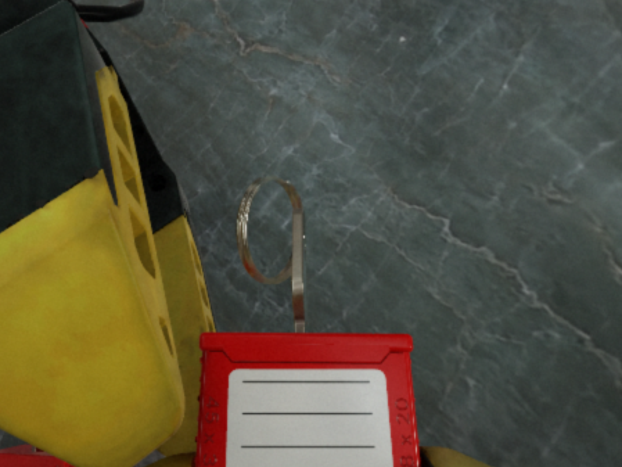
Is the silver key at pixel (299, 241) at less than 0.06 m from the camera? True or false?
false

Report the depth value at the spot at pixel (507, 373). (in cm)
18.0 cm

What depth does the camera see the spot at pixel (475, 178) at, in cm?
20.7 cm

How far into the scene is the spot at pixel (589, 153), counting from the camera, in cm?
19.8 cm

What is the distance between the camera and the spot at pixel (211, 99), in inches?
10.3 in

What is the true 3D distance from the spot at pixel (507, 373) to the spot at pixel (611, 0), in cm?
15.5 cm

